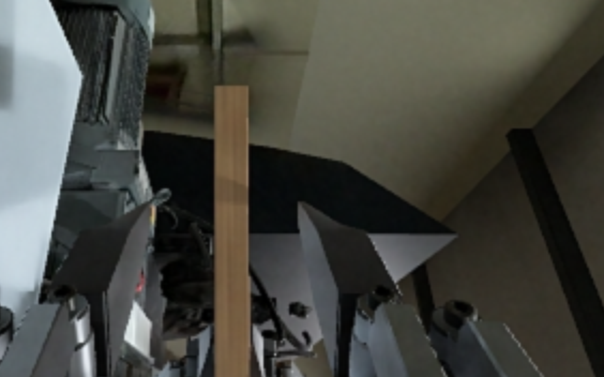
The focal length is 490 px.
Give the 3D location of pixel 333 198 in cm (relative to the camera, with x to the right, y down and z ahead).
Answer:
(6.7, 1.6, 116.7)

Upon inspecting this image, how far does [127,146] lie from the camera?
729 millimetres

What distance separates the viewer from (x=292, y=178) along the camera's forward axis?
3.851ft

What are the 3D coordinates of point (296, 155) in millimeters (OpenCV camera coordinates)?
(-16, -85, 1202)

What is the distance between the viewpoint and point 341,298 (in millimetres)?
105

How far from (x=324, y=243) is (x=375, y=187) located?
42.70 inches

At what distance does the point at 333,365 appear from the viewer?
0.369ft

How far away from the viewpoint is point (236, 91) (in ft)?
0.529

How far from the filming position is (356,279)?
0.109 metres

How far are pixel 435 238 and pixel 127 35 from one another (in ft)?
2.668

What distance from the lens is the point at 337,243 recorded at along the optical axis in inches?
4.82

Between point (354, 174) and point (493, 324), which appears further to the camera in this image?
point (354, 174)

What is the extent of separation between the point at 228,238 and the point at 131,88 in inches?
26.47

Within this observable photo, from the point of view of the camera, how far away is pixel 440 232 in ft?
3.835

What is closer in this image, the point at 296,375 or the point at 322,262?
the point at 322,262

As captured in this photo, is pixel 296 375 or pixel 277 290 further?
pixel 277 290

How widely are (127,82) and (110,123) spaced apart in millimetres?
89

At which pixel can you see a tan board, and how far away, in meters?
(228,116), 0.162 meters
